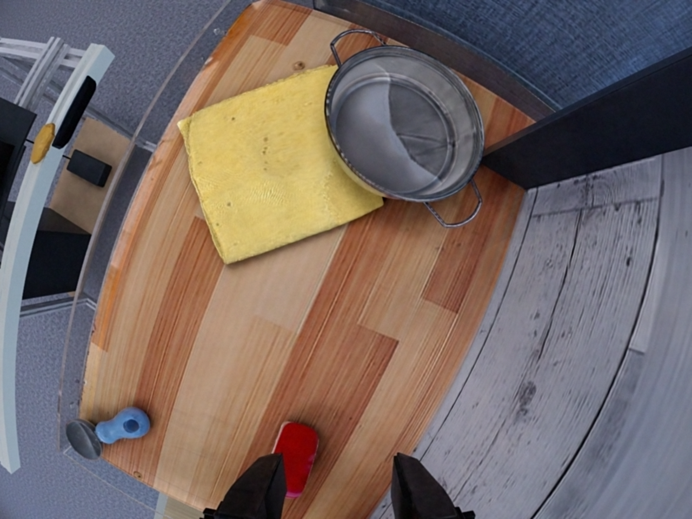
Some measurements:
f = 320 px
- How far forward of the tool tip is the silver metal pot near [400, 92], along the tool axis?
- 0.062 metres in the pointing direction.
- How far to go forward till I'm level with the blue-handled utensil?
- About 0.050 metres, forward only.
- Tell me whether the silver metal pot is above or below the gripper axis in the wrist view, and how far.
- Jog 0.212 metres up.
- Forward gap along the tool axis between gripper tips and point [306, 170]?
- 0.056 metres from the fingertips.
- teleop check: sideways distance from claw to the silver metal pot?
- Something like 0.039 metres right.
